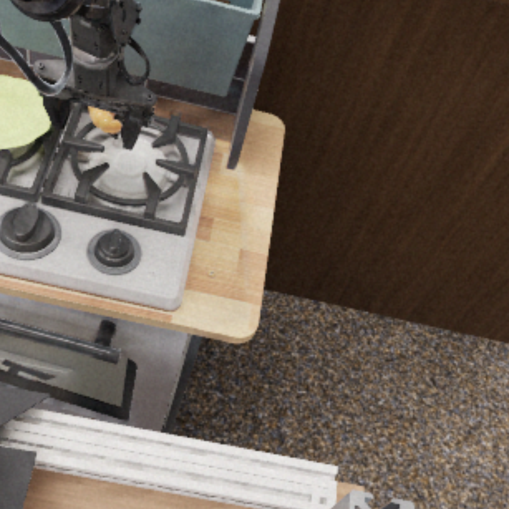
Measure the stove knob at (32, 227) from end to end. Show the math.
Physical span ≈ 4.6 cm
Endpoints: (1, 242), (49, 219)
Apparent span = sqrt((49 - 1)^2 + (242 - 219)^2) = 53 px
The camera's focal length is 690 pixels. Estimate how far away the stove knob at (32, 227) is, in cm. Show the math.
Distance = focal length * physical span / apparent span = 690 * 4.6 / 53 = 59.9 cm
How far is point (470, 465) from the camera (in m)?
1.185
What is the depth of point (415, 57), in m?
0.836
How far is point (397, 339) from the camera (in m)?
1.293
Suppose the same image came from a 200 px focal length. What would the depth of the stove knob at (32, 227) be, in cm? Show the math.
Distance = focal length * physical span / apparent span = 200 * 4.6 / 53 = 17.4 cm
